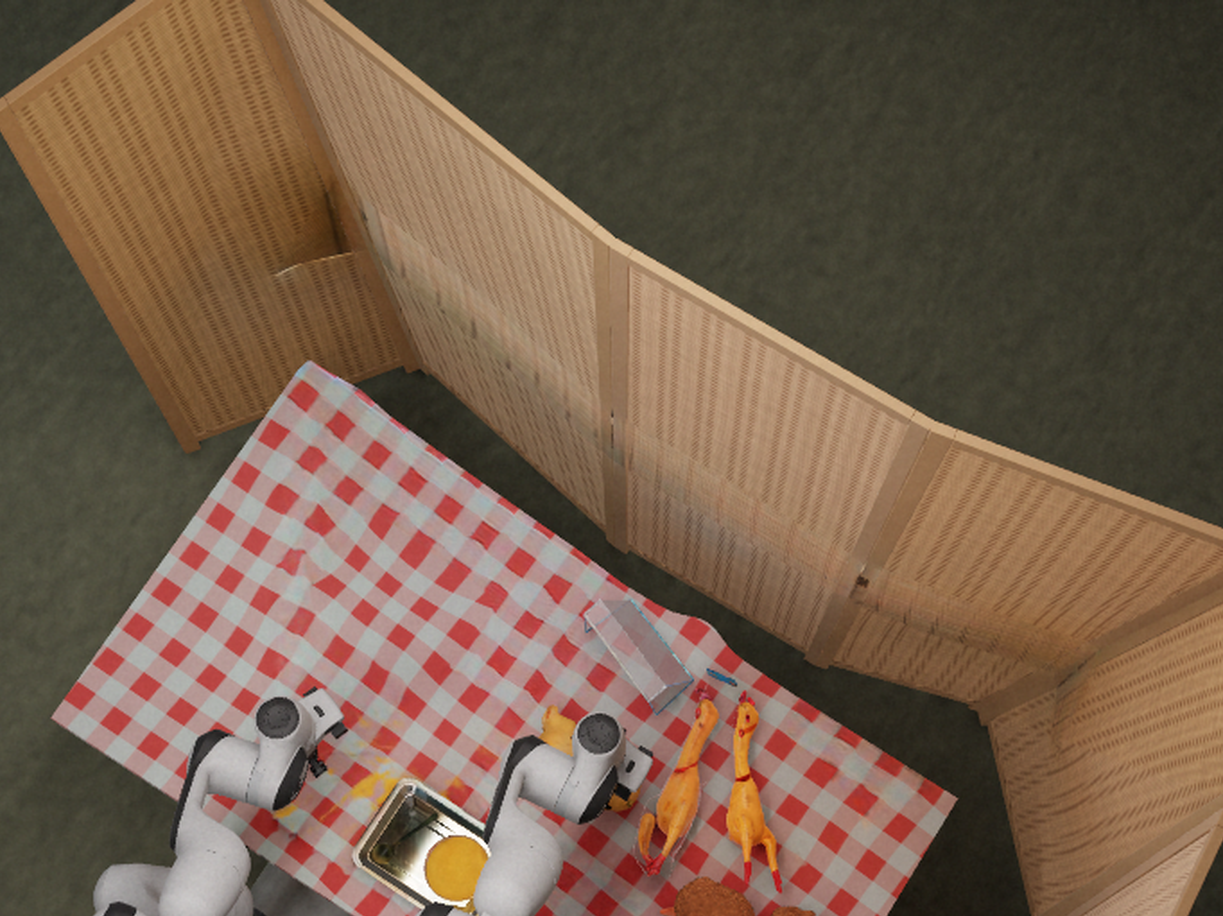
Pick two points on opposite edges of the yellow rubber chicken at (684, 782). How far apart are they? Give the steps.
Actual size ≈ 38.2 cm
Opposite edges: (645, 872), (731, 677)
Size in the image = sqrt((731 - 645)^2 + (872 - 677)^2) = 213 px
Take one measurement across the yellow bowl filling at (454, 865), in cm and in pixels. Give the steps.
Actual size ≈ 11.0 cm
Opposite edges: (442, 897), (466, 838)
Size in the image = sqrt((466 - 442)^2 + (897 - 838)^2) = 64 px
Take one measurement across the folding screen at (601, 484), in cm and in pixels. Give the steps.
Actual size ≈ 215.3 cm
Opposite edges: (7, 142), (1222, 841)
Size in the image = sqrt((1222 - 7)^2 + (841 - 142)^2) = 1402 px
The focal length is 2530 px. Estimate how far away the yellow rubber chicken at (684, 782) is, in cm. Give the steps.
Depth = focal length * actual size / size in the image = 2530 * 38.2 / 213 = 453.7 cm
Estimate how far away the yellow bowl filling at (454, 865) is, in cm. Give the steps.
Depth = focal length * actual size / size in the image = 2530 * 11.0 / 64 = 434.8 cm
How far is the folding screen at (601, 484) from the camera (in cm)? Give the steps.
Depth = focal length * actual size / size in the image = 2530 * 215.3 / 1402 = 388.5 cm
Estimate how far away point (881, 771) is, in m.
4.508
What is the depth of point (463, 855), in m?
4.410
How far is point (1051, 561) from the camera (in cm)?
400.9
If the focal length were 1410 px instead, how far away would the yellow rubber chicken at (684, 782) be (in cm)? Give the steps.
Depth = focal length * actual size / size in the image = 1410 * 38.2 / 213 = 252.9 cm
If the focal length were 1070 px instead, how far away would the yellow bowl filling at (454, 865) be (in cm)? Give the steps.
Depth = focal length * actual size / size in the image = 1070 * 11.0 / 64 = 183.9 cm
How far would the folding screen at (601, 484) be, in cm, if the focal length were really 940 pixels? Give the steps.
Depth = focal length * actual size / size in the image = 940 * 215.3 / 1402 = 144.4 cm
